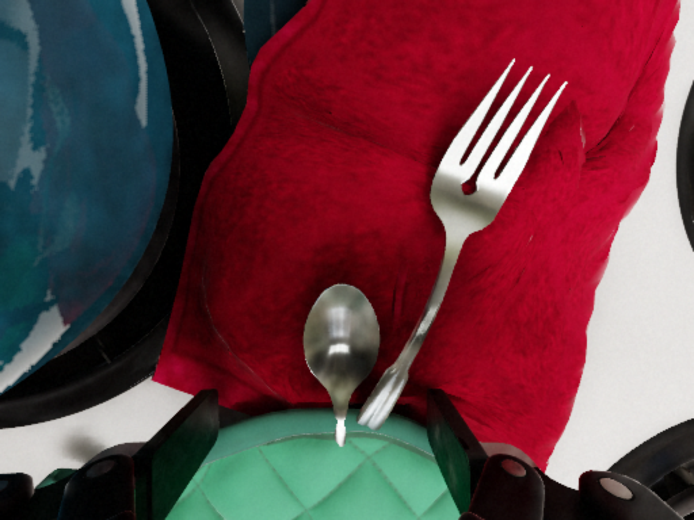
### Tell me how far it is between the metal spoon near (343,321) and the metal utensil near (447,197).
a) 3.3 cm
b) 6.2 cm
b

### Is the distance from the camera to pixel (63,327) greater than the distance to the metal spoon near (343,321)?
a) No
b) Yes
a

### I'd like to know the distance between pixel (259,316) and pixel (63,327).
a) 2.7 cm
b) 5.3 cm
b

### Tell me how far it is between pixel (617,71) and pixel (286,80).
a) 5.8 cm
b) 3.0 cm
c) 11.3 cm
c

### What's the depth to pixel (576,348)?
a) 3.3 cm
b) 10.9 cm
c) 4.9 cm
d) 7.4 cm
b

